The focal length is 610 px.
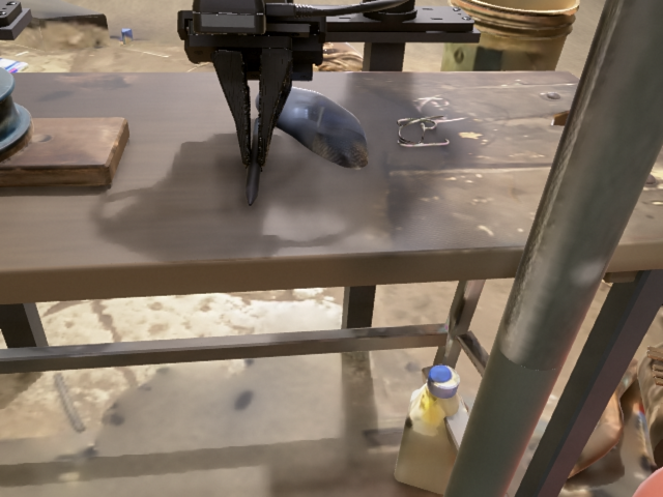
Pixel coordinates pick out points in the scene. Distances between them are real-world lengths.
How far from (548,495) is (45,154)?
54.1 cm

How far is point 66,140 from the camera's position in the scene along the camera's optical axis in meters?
0.437

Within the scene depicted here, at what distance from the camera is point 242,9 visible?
35.3 cm

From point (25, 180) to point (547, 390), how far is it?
37.3cm

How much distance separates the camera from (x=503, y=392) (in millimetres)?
407

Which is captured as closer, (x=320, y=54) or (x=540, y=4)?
(x=320, y=54)

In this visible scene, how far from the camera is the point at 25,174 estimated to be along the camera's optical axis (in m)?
0.408

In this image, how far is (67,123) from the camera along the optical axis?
45.9 centimetres

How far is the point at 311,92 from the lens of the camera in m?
0.547

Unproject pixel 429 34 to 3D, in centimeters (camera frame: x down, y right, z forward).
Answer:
(-24.9, 11.4, 71.4)

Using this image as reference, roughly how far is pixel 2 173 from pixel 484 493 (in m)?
0.420

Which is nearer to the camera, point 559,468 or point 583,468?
point 559,468

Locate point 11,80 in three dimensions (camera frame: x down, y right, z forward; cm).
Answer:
(-11.6, -22.1, 42.4)

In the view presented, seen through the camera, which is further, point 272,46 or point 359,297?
point 359,297

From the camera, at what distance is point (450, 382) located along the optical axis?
0.753m

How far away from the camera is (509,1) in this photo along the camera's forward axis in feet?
5.486

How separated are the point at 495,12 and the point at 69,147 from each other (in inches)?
48.38

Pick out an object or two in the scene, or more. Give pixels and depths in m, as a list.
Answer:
- white bottle [422, 463]: 0.805 m
